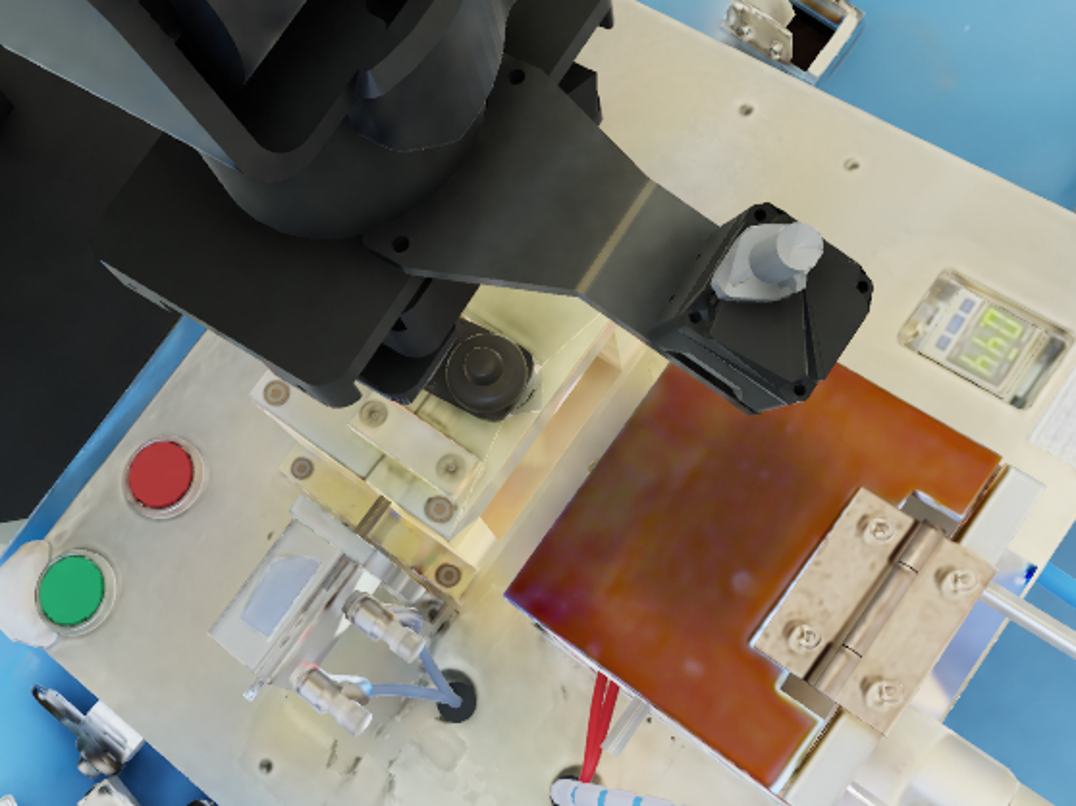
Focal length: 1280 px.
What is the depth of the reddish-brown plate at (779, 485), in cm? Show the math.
Physical size ≈ 10.5 cm
Endpoints: (639, 695), (856, 372)
Size in pixels = √((856 - 639)² + (695 - 372)²) = 389 px
Depth = focal length × physical size / size in pixels = 1280 × 10.5 / 389 = 34.6 cm
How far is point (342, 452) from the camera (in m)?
0.386
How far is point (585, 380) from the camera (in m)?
0.430
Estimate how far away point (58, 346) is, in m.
1.228
